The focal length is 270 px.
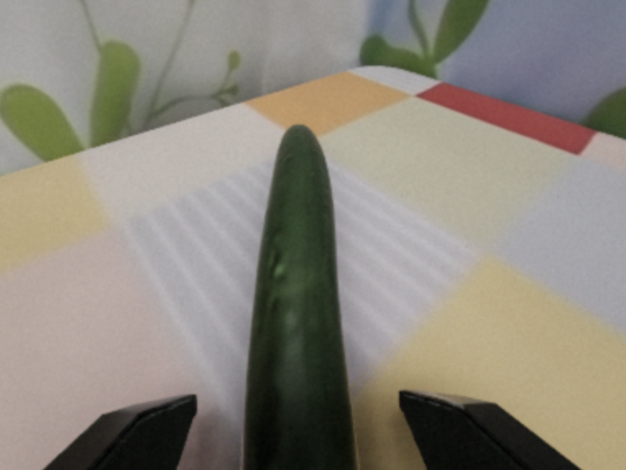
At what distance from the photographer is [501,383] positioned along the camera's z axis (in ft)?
0.339

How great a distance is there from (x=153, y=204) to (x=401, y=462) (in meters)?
0.169

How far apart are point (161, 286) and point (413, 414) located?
4.34 inches

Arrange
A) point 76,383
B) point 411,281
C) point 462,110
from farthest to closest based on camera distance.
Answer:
point 462,110
point 411,281
point 76,383

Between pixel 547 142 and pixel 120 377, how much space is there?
0.314m

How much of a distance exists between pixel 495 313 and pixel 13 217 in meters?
0.256

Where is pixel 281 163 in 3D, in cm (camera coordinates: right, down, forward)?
(-1.8, -3.7, 14.0)

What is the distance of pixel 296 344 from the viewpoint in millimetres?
75

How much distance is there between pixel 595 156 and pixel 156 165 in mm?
319

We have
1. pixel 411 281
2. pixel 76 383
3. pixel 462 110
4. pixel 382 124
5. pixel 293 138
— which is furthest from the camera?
pixel 462 110

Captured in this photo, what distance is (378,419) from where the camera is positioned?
0.092 metres

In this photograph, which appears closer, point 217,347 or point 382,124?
point 217,347

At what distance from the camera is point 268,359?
74 millimetres

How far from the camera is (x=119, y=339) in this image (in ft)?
0.333

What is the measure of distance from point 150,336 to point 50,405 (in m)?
0.036

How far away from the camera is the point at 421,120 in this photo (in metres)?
0.245

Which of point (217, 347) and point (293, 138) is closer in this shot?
point (217, 347)

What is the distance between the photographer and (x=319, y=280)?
0.091 meters

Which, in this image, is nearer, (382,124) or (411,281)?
(411,281)

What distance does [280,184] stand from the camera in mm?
125

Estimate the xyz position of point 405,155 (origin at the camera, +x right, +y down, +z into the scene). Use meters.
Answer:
(0.066, -0.059, 0.206)

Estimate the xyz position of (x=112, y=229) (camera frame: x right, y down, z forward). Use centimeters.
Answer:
(-11.3, -0.3, 14.0)

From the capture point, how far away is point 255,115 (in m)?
0.239
